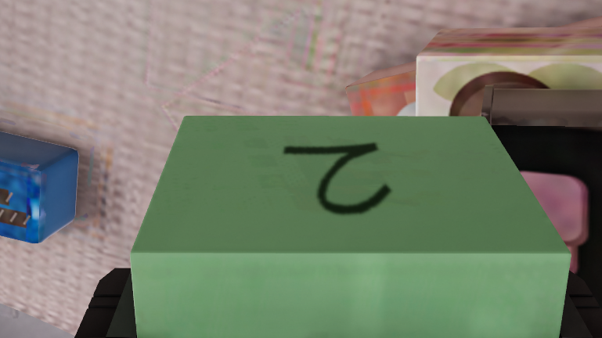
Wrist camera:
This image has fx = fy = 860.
- camera depth of the blue long cookie package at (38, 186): 45 centimeters
- the blue long cookie package side-to-side offset relative to the gripper: left by 15 centimeters
